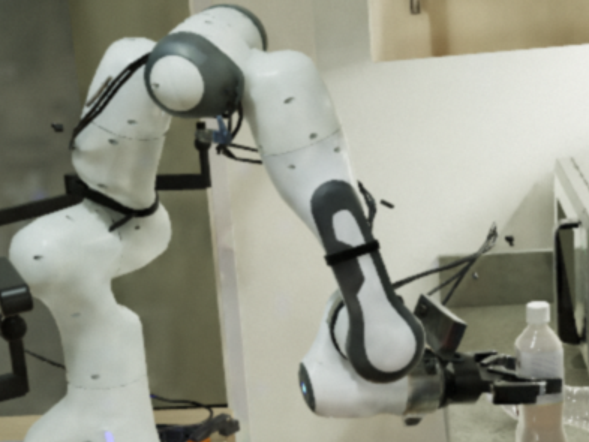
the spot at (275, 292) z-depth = 2.5 m
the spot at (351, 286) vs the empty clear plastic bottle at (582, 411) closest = the spot at (351, 286)
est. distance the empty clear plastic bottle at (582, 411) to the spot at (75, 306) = 0.7 m
